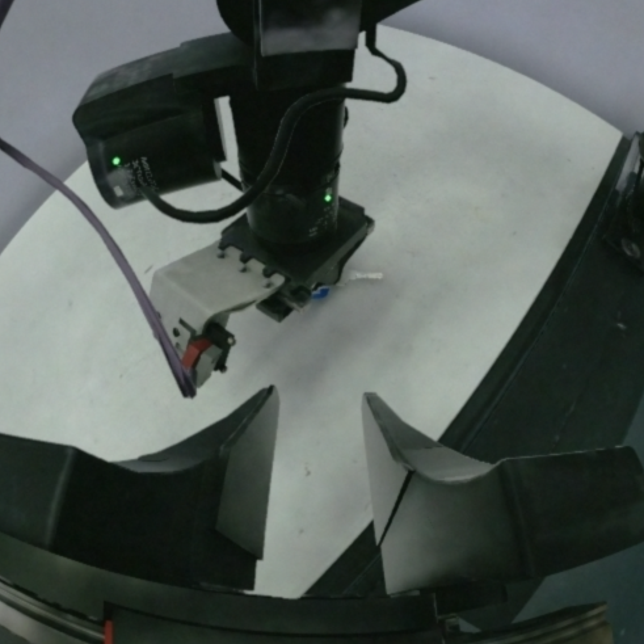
I want to know how far the spot at pixel [353, 558] is from the camera. (Unit: cm) Answer in a sentence.
Answer: The distance between the lens and the spot at pixel [353, 558] is 24.8 cm.
distance from the spot at pixel [295, 253] to the spot at pixel [323, 243], in cm? Answer in a sentence.
Answer: The real-world distance between the spot at pixel [295, 253] and the spot at pixel [323, 243] is approximately 1.8 cm.
Could you check which is nearer to the camera, the spot at pixel [295, 253] or the spot at pixel [409, 8]? Answer in a sentence.
Answer: Weighing the spot at pixel [295, 253] against the spot at pixel [409, 8] for camera distance, the nearer is the spot at pixel [295, 253].
